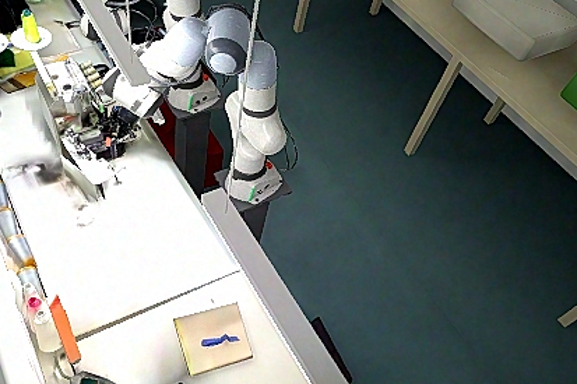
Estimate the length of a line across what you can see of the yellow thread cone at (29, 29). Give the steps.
Real size ~ 11.6 cm
Endpoints: (23, 10), (34, 41)
Size in pixels = sqrt((34 - 23)**2 + (41 - 10)**2) = 33 px
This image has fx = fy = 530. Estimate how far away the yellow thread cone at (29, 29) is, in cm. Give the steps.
Distance from the camera = focal length * real size / size in pixels = 530 * 11.6 / 33 = 186.3 cm
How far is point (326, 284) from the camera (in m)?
2.687
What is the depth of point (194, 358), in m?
1.507
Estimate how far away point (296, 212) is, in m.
2.938
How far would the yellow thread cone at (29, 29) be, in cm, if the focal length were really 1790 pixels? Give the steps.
Distance from the camera = focal length * real size / size in pixels = 1790 * 11.6 / 33 = 629.2 cm
